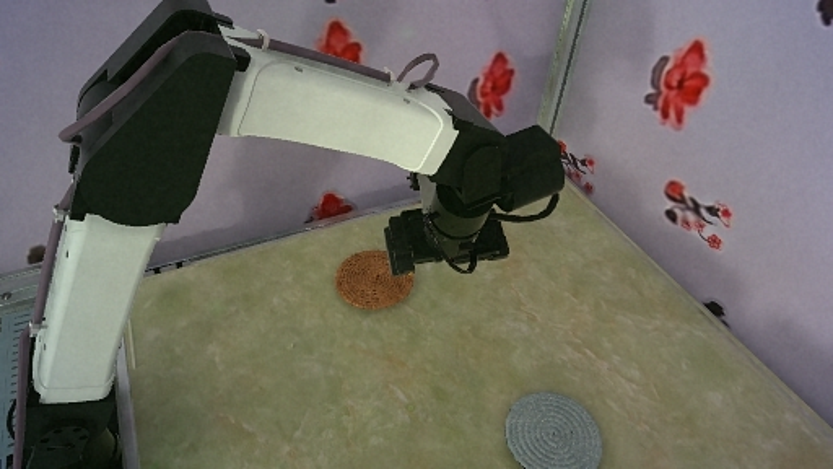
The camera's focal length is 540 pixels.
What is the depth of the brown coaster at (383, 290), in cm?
74.3
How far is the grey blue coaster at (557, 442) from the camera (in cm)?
60.8
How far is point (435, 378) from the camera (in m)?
0.64
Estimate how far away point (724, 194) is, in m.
0.69
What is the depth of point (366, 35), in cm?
72.6
